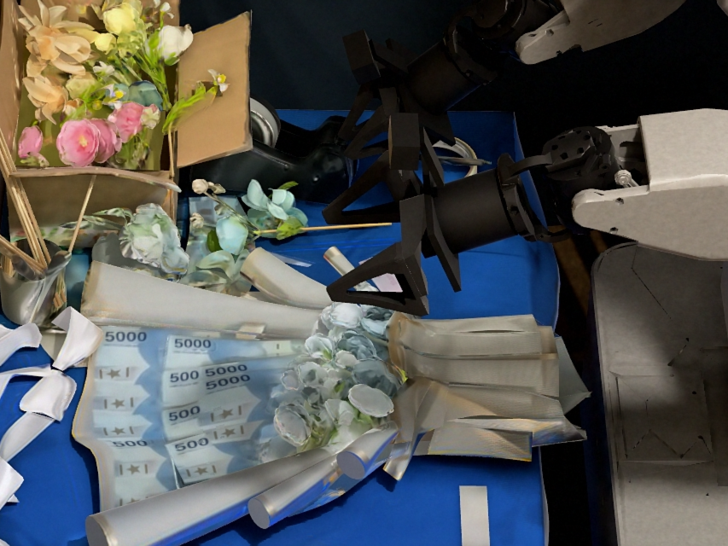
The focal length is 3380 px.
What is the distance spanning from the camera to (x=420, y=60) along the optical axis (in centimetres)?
320.6

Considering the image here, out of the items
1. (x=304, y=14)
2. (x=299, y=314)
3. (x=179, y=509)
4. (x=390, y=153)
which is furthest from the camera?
(x=304, y=14)

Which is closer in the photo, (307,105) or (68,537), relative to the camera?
(68,537)

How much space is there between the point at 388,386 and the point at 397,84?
1.004 ft

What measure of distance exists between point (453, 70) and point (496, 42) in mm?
57

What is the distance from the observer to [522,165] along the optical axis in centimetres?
266.9

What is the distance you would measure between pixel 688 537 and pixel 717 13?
0.74 metres

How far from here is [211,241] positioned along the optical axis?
10.878ft

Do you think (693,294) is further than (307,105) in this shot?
No

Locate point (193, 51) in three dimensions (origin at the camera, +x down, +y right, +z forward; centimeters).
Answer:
(-22.2, -17.1, 339.6)

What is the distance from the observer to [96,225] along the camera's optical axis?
3272mm

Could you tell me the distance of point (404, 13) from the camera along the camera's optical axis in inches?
140.46

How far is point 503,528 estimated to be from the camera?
307.1 cm

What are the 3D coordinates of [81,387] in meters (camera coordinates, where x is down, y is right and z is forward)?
(0.108, -0.267, 3.195)

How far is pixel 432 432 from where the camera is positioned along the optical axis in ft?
10.36

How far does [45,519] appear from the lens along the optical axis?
306.9 centimetres

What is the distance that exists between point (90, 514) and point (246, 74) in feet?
1.67
